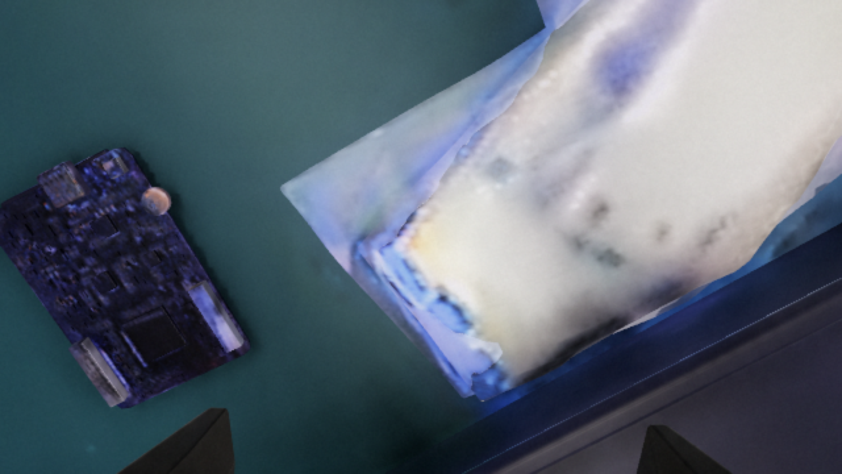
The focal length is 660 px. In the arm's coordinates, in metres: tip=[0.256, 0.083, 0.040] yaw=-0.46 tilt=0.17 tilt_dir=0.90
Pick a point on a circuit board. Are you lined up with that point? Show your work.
Circuit board: pixel (74, 242)
Going straight down, the gripper lands at: (425, 303)
Gap right in the picture ~ -0.087 m
Gap up in the picture ~ 0.013 m
Picture right, in the arm's axes = (cos(yaw), sin(yaw)) = (cos(-0.46), sin(-0.46)) = (0.896, -0.444)
Picture up, in the arm's axes = (-sin(yaw), cos(yaw)) = (0.444, 0.896)
Move = gap right * picture right + gap up * picture up = -0.087 * (0.896, -0.444) + 0.013 * (0.444, 0.896) = (-0.072, 0.050) m
Target = tip + move = (0.256, 0.083) + (-0.072, 0.050) = (0.184, 0.133) m
Distance to move = sqrt((-0.072)**2 + 0.050**2) = 0.088 m
Lined up (within 0.02 m)? 0.088 >= 0.02, so no
